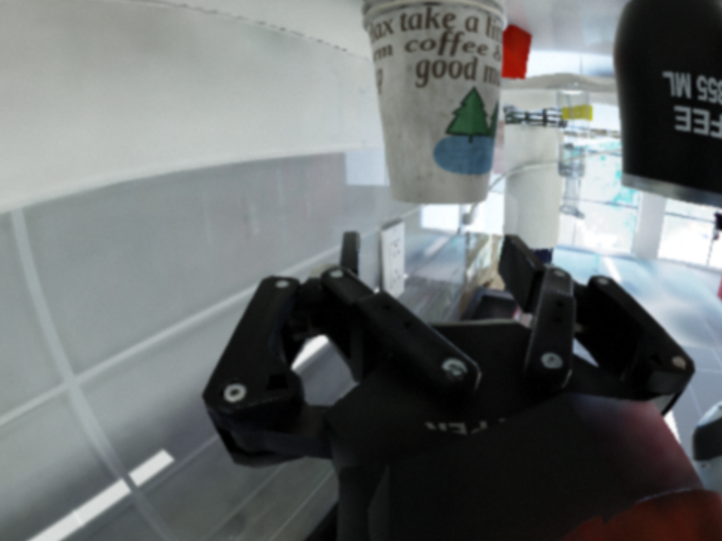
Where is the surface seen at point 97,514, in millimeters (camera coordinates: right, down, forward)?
(-178, 168, 148)

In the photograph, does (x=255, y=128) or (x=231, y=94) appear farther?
(x=255, y=128)

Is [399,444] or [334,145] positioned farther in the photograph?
[334,145]

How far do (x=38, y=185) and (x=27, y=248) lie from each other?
0.032 meters

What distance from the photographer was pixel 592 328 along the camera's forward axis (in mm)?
118

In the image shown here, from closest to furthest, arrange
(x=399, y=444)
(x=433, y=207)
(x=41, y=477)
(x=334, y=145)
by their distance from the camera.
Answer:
(x=399, y=444) → (x=41, y=477) → (x=334, y=145) → (x=433, y=207)

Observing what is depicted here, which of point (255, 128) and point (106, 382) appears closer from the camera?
point (106, 382)

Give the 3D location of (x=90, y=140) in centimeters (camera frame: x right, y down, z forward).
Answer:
(-13.7, -6.6, 13.1)

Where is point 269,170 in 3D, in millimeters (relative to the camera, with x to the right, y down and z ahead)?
(-73, -80, 265)

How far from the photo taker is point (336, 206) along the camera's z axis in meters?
0.358

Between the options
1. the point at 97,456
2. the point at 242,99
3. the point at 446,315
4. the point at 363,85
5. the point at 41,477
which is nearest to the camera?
the point at 41,477

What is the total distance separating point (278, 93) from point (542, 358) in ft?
0.843

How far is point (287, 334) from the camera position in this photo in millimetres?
119

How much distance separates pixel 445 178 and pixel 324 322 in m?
0.104

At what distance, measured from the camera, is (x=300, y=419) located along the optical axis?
7.8 centimetres

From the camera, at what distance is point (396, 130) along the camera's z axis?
0.582ft

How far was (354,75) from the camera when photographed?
1.086 ft

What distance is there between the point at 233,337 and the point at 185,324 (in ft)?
0.502

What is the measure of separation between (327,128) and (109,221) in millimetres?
213

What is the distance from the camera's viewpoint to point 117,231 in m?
0.163

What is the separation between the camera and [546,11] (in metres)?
0.165

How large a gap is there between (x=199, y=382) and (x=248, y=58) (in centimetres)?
23.9

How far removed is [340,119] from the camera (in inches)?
12.76
